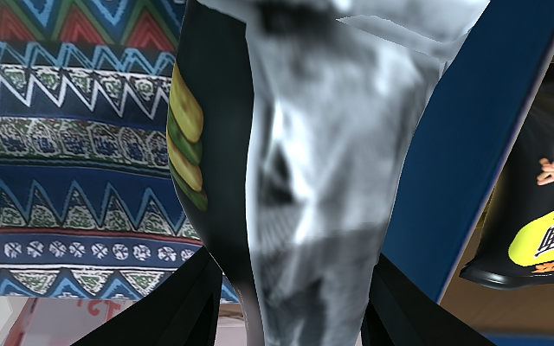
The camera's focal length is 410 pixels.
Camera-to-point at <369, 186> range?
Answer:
83 mm
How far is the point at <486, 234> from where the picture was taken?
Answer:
186 mm
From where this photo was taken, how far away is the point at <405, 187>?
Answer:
187 mm
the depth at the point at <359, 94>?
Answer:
75 mm
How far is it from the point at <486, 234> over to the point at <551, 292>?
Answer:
75 mm
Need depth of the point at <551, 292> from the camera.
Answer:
223 mm
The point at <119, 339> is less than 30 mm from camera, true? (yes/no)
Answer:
no
